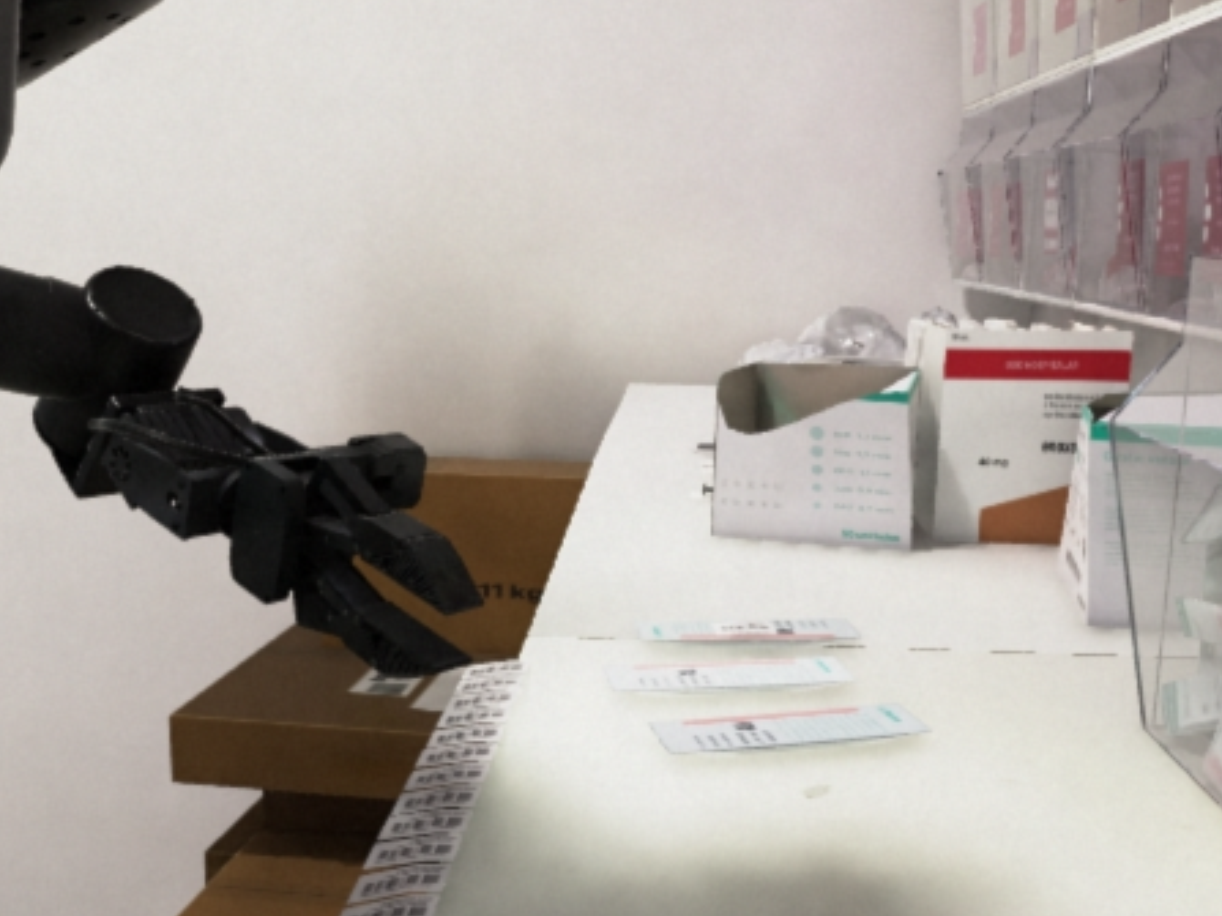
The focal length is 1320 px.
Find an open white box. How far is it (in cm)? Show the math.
Pixel: (843, 447)
Opposite edges: (714, 447), (915, 458)
Size in the image = sqrt((915 - 714)^2 + (458 - 447)^2) = 201 px
True size: about 14.7 cm
Depth = focal length * true size / size in the image = 1320 * 14.7 / 201 = 96.5 cm
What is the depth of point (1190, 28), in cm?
102.8
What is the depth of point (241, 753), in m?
1.63
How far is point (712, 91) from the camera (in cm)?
190.1
